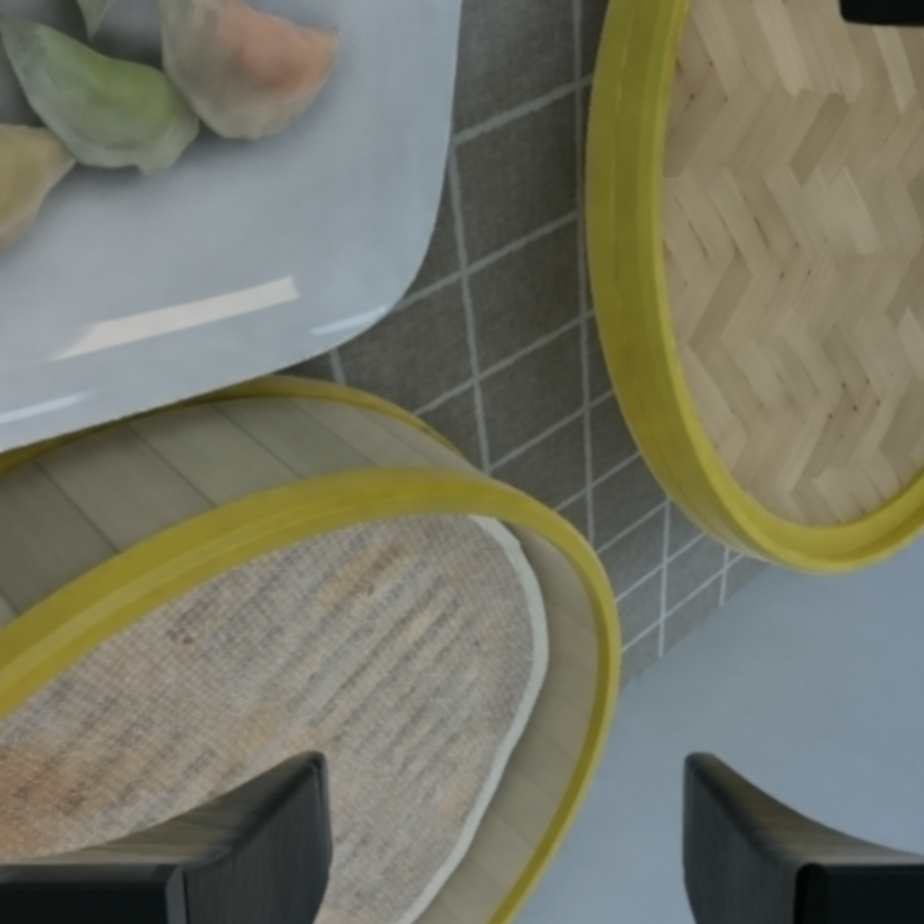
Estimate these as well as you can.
How do I reposition the tool tip sideways and up or down so it's aimed at the pale pink dumpling at pixel <209, 42>? In cm, please. -> 5.7 cm to the left and 13.4 cm up
What's the left/right, up/down, in/out move that gets the jaws onto pixel <151, 224>? In cm, please. -> 7.8 cm to the left, 10.3 cm up and 7.0 cm forward
side-to-side offset of pixel <606, 842> from fingertips
In cm, please. -> 3.9 cm to the right
How far ahead of the fingertips is the pale pink dumpling at pixel <209, 42>, measured along the gripper's pointing direction? In cm, please. -> 4.7 cm
